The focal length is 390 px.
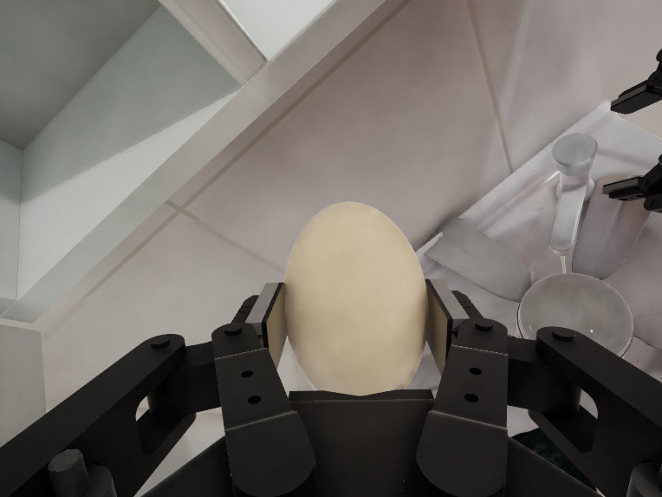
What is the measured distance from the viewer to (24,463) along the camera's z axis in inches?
2.65

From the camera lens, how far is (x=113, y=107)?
0.194m

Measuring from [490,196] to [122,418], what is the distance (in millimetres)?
482

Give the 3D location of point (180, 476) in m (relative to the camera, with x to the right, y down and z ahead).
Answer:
(-0.025, 0.038, 0.065)

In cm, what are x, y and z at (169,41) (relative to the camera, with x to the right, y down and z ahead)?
(-7.8, -10.0, 18.9)

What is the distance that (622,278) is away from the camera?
1.461 ft

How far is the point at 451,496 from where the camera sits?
5.0 cm

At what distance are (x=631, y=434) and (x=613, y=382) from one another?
10 millimetres

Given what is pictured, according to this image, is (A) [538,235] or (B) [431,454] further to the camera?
(A) [538,235]

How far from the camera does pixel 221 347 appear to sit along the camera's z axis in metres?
0.102

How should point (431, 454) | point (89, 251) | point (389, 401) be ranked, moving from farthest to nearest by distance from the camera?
1. point (89, 251)
2. point (389, 401)
3. point (431, 454)

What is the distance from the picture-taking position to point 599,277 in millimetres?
385

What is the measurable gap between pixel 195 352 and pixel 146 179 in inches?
3.15

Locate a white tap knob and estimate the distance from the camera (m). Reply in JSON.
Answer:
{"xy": [571, 155], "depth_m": 0.399}

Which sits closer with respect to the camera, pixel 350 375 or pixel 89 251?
pixel 350 375

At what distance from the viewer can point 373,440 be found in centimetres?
7.1

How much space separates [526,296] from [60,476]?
1.301 ft

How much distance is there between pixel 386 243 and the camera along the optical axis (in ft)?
0.469

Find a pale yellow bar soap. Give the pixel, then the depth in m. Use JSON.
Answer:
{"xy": [360, 350], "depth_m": 0.134}
